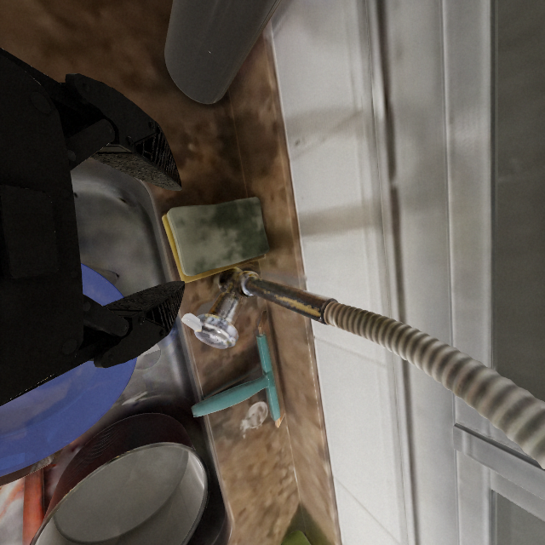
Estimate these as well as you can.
how far away is the silver tap knob @ column 215, row 331 from the camera in this shot -> 211 millimetres
Give the depth of the teal squeegee @ column 266, row 352 relative to the camera. -> 296 millimetres
depth of point column 477, row 405 -> 73 millimetres
is the camera less than 50 millimetres away from point column 496, row 401 -> no
